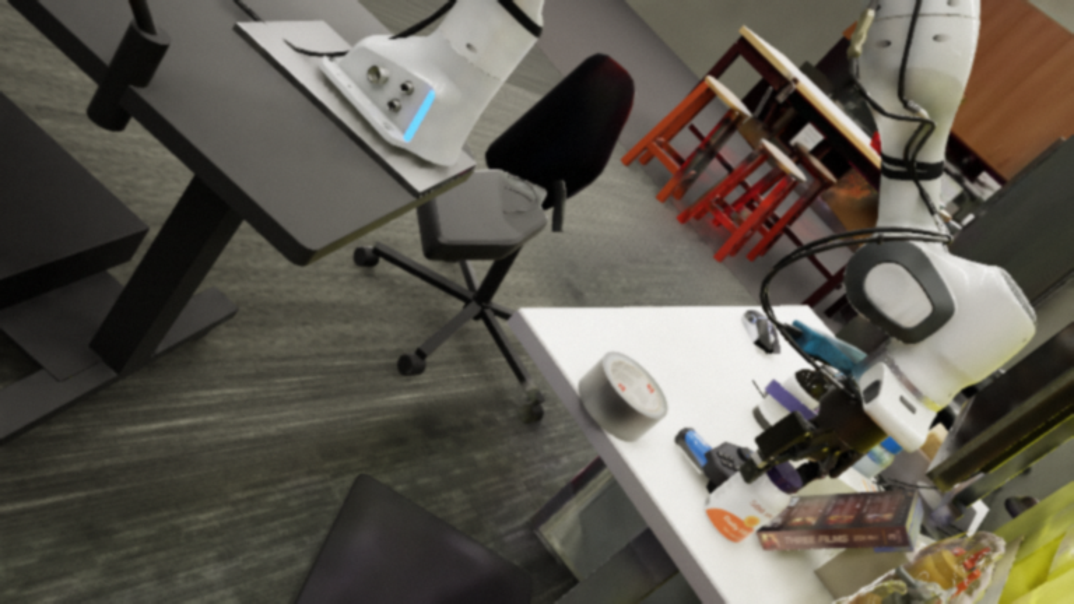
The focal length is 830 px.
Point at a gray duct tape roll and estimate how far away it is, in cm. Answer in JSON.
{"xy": [625, 417], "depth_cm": 96.5}
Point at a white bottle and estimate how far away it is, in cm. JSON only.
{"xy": [744, 515], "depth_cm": 95.7}
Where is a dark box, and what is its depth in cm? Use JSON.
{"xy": [891, 513], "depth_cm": 98.4}
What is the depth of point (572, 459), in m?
2.284
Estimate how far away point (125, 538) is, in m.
1.308
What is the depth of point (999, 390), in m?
1.558
